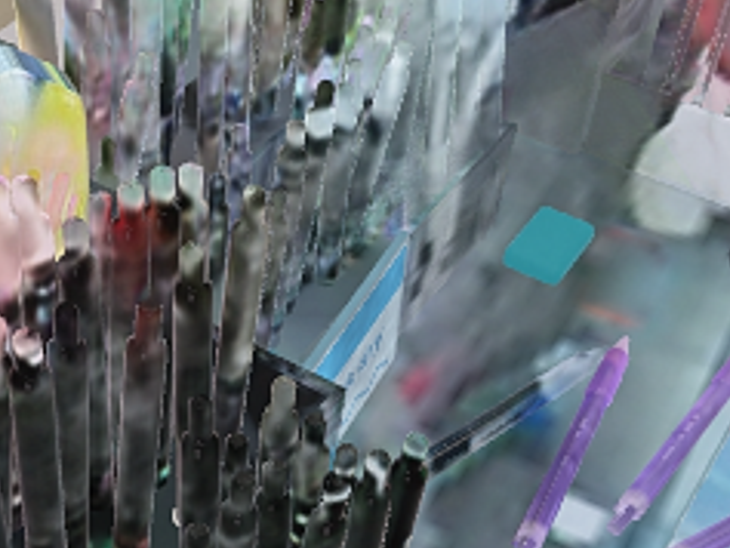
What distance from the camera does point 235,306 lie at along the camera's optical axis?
15.65 inches

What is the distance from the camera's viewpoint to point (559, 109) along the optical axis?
762 millimetres

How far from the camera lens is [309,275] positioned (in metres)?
0.593

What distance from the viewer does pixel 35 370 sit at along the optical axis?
1.087 feet

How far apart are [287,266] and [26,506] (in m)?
0.194

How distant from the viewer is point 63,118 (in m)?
0.363

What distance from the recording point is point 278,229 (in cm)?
48.4

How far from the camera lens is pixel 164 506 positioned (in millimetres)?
421

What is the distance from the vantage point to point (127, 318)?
0.383m

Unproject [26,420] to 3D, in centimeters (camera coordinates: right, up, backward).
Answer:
(-7.7, -3.3, -33.8)

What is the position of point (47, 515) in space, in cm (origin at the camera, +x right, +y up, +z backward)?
(-7.7, -5.9, -35.9)

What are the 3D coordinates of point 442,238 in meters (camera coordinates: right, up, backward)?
(0.032, 0.015, -0.647)

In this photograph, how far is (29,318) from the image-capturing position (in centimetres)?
36.9
